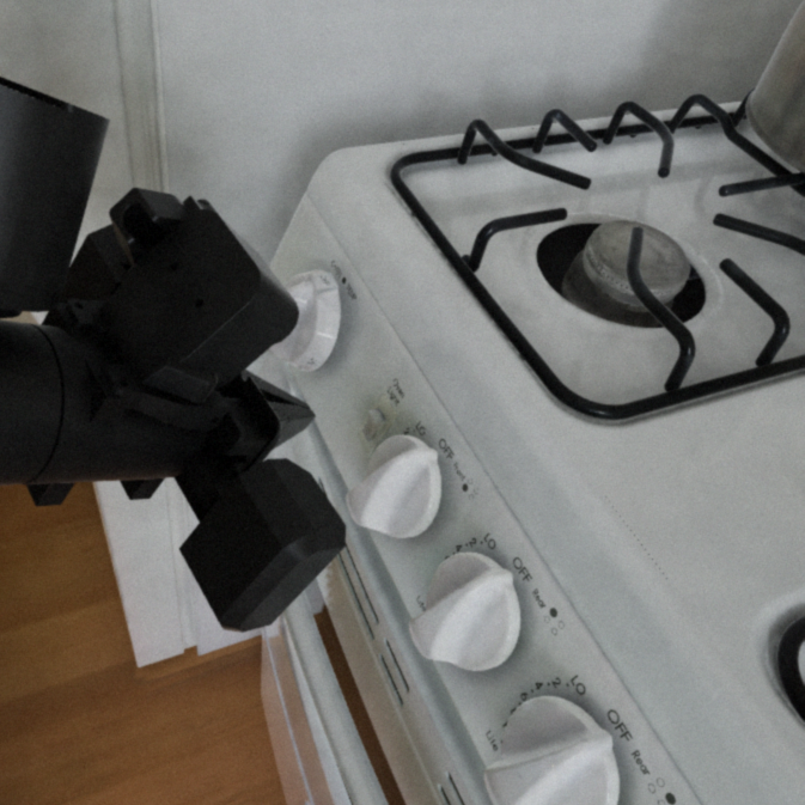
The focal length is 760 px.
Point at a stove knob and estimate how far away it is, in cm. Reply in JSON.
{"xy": [543, 773], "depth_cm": 27.7}
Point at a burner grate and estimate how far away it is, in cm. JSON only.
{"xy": [739, 379], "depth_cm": 36.7}
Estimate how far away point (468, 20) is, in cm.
54.8
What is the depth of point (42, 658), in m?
1.185
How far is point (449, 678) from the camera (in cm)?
36.1
